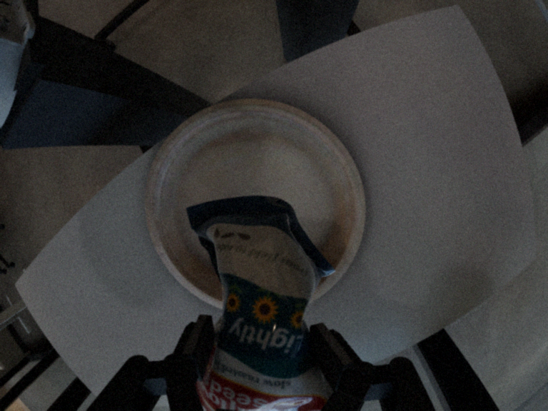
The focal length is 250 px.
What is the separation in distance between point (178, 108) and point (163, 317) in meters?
0.500

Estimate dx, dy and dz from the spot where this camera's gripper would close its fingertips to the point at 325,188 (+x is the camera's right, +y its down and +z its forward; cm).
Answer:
(5.8, -9.3, 10.2)

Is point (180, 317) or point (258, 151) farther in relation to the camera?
point (180, 317)

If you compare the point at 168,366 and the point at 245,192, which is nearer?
the point at 168,366

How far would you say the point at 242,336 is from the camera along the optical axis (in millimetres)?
113

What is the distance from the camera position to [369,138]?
22.6 centimetres

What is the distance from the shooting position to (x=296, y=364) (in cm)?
10.6

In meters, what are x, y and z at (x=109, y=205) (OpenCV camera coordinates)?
(-0.209, 0.000, 0.268)

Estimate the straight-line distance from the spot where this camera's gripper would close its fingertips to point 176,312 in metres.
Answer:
0.206

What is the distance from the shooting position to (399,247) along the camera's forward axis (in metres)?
0.245

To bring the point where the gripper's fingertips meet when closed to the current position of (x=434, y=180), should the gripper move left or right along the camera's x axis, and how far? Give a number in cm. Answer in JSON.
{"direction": "right", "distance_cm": 18.0}

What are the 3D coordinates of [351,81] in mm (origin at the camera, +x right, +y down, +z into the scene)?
(77, -123, 216)

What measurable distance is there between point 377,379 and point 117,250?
320 mm

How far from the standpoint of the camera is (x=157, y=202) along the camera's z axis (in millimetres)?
239

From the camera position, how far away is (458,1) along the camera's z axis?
0.705 metres

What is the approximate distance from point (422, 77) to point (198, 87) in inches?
37.19

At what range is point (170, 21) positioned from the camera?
0.873 metres

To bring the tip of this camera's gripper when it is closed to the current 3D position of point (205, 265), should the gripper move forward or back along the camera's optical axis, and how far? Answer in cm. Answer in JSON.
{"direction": "forward", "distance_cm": 13.1}

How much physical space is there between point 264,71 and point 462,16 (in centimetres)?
82.9

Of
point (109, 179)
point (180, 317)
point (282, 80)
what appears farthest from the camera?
point (109, 179)

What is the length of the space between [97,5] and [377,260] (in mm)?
1821

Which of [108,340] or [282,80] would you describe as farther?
[108,340]

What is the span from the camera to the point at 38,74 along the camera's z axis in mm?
167

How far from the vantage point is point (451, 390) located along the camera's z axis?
19.3 centimetres

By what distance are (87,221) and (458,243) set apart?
48.3 centimetres

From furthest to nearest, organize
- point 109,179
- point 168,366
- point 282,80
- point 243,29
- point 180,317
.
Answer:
1. point 109,179
2. point 243,29
3. point 180,317
4. point 282,80
5. point 168,366

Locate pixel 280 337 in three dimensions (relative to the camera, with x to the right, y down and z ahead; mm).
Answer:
(3, 62, 106)
